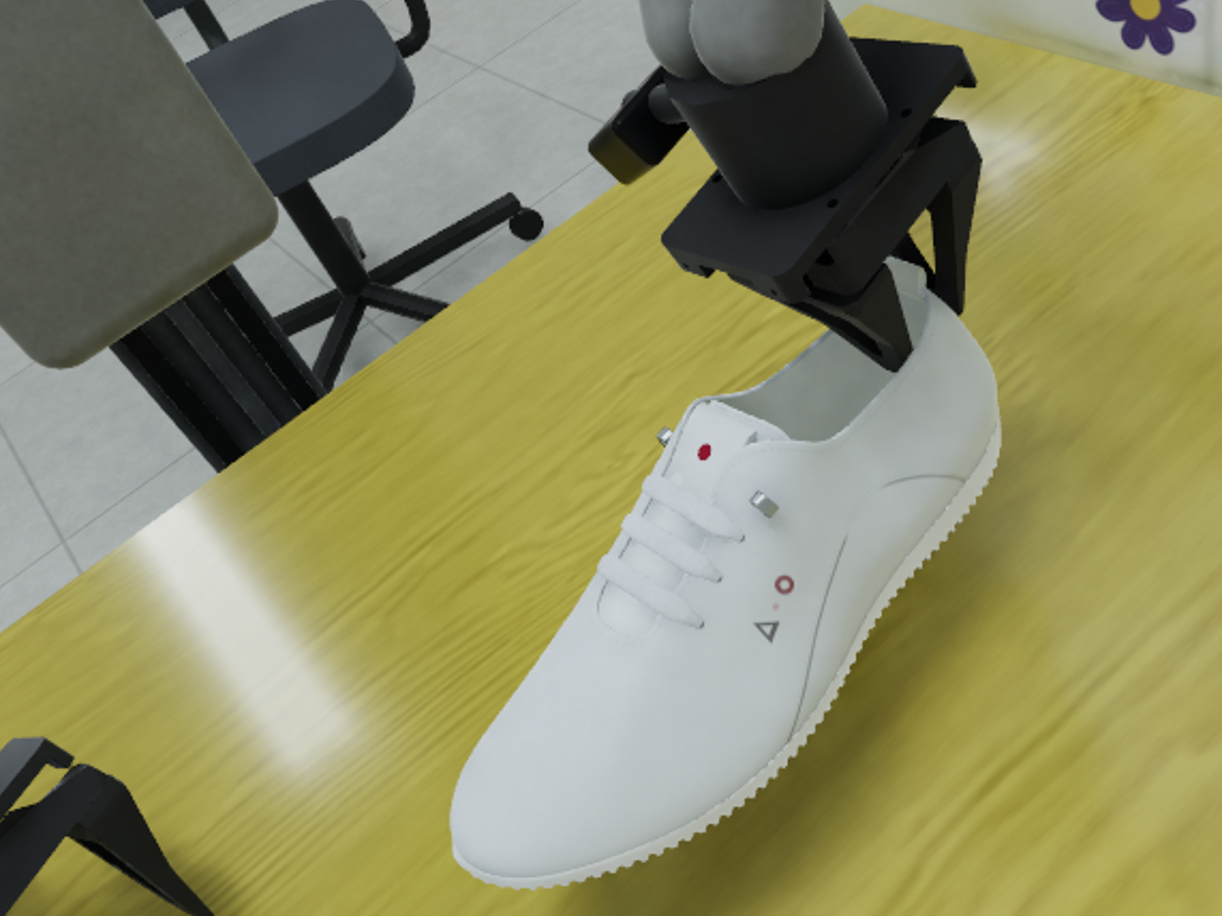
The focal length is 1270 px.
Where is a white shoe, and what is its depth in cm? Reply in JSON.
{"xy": [634, 694], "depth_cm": 41.3}
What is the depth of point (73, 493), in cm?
212.6
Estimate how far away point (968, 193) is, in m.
0.433
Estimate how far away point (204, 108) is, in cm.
73.4
